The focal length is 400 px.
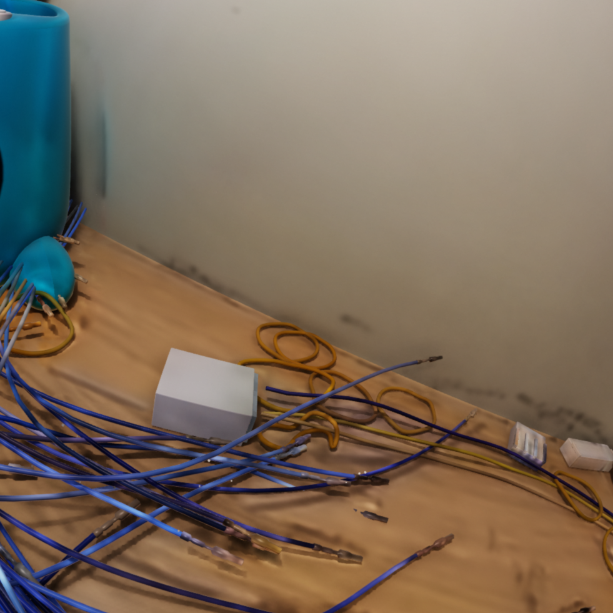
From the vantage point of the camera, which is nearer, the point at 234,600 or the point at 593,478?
the point at 234,600

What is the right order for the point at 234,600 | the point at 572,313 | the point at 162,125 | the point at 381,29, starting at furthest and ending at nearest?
the point at 162,125 → the point at 572,313 → the point at 381,29 → the point at 234,600

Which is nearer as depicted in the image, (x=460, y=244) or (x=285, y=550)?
(x=285, y=550)

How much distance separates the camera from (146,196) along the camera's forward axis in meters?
0.208

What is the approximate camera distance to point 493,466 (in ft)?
0.529

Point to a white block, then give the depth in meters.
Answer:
[179, 401], 0.120 meters

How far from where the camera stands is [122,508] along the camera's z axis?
3.30 inches

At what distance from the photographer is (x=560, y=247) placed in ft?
0.522

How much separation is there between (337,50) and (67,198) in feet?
0.498

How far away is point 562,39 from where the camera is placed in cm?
12.2

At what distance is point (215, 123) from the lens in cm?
18.1

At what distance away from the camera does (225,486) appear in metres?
0.116

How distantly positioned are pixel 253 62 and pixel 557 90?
0.141 m

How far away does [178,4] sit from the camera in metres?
0.160

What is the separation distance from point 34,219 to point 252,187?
0.346 feet

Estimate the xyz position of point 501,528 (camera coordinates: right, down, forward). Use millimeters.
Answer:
(76, 89, 129)

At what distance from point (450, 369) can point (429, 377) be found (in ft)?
0.039

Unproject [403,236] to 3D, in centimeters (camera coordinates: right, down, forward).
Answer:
(4.5, -3.2, 17.9)
